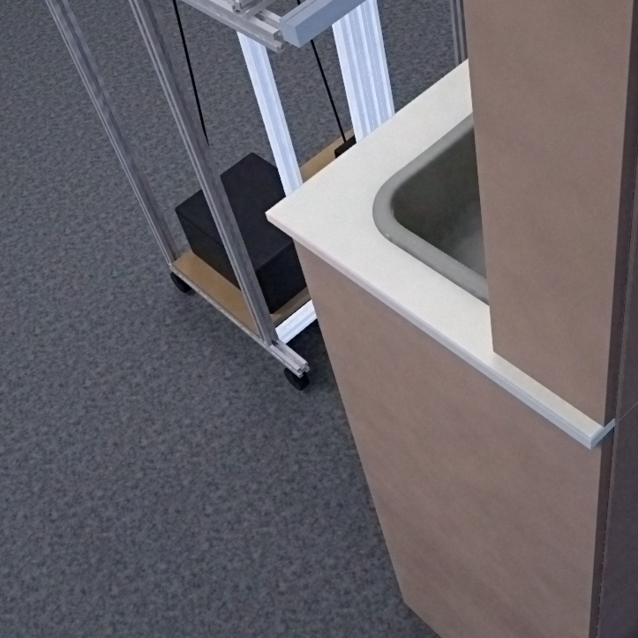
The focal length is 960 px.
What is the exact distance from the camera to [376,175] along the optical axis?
0.664 meters

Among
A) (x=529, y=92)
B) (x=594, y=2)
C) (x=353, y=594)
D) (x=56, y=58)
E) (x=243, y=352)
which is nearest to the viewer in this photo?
(x=594, y=2)

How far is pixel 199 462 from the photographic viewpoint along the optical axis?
1363mm

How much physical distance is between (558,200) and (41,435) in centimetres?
118.0

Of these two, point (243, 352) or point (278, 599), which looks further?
point (243, 352)

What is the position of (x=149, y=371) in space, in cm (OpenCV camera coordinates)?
(-26.1, 8.0, 148.7)

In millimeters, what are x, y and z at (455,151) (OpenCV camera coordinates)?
(95, -116, 668)

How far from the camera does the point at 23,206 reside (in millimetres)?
1796

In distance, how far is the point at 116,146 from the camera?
132.3 centimetres

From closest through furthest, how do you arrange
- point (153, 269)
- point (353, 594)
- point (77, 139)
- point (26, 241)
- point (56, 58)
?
point (353, 594)
point (153, 269)
point (26, 241)
point (77, 139)
point (56, 58)

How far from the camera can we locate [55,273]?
5.464 ft

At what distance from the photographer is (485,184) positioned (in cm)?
44.8

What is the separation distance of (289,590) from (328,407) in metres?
0.277

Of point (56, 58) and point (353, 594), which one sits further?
point (56, 58)

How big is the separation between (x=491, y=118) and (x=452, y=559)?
57.0 centimetres

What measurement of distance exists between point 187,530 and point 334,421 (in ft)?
0.827

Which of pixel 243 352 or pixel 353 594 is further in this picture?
pixel 243 352

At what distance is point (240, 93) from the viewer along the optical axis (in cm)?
188.4

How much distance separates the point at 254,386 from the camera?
4.688ft

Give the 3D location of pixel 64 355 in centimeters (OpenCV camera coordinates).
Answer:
(-40.7, 5.8, 154.1)

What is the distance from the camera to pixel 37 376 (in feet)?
5.000

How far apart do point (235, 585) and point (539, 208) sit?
920mm

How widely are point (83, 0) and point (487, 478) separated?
1.872 m
